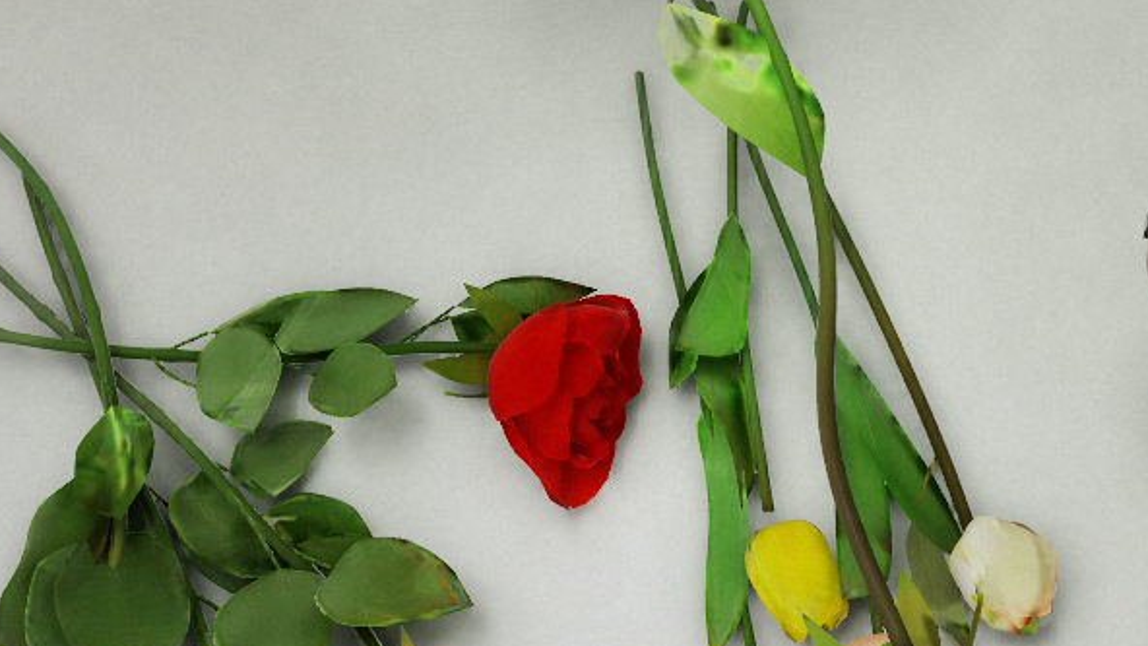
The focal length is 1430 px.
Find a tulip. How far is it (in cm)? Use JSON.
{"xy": [716, 303], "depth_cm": 54.6}
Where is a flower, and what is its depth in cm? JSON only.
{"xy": [724, 606], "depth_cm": 51.6}
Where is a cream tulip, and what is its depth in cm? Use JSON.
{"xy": [1013, 592], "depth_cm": 48.5}
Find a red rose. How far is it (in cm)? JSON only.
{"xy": [768, 111], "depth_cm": 42.5}
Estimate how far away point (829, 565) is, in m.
0.502
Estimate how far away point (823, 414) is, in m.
0.374
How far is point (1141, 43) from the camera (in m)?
0.592
